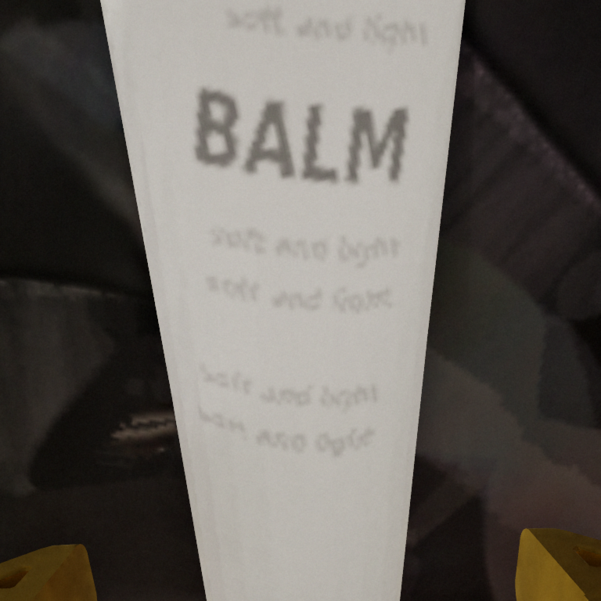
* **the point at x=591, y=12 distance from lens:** 3.0 inches
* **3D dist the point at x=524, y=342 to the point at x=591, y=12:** 1.8 inches
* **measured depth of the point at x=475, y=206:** 3.3 inches
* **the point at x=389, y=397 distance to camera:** 3.2 inches
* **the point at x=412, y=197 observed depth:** 3.0 inches
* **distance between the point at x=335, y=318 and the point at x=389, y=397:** 0.5 inches
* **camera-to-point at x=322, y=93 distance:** 2.8 inches
